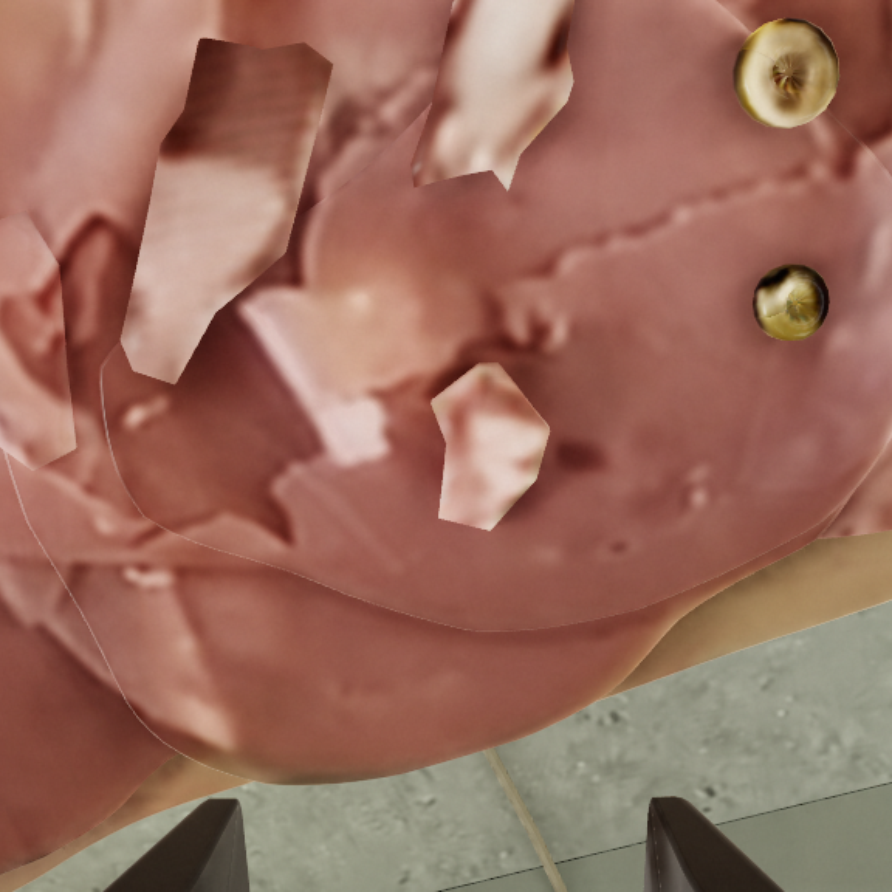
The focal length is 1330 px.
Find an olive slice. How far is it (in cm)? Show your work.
Position in the image: (792, 61)
Edges: (785, 18), (785, 128)
Size in pixels = 128 − 18 = 110 px
Physical size ≈ 1.5 cm
Distance from the camera = focal length × physical size / size in pixels = 1330 × 1.5 / 110 = 18.1 cm
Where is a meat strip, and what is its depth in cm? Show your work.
Position in the image: (494, 109)
Edges: (436, 78), (559, 110)
Size in pixels = √((559 − 436)² + (110 − 78)²) = 127 px
Physical size ≈ 1.8 cm
Distance from the camera = focal length × physical size / size in pixels = 1330 × 1.8 / 127 = 18.9 cm
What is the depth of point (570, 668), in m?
0.228
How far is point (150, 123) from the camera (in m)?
0.197
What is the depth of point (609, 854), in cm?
138.8
